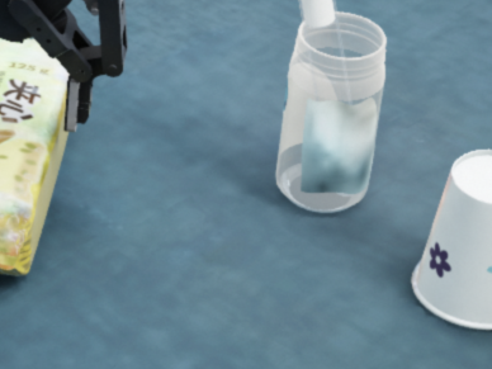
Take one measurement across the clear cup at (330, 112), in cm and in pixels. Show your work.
Physical size: about 12.1 cm
Endpoints: (316, 211), (346, 12)
Size in pixels = sqrt((346 - 316)^2 + (211 - 12)^2) = 201 px
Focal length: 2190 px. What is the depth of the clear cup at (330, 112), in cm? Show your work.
Depth = focal length * physical size / size in pixels = 2190 * 12.1 / 201 = 131.8 cm
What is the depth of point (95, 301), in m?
1.250
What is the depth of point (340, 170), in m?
1.305
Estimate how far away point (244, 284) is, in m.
1.270
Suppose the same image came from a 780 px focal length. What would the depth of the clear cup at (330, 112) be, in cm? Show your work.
Depth = focal length * physical size / size in pixels = 780 * 12.1 / 201 = 47.0 cm
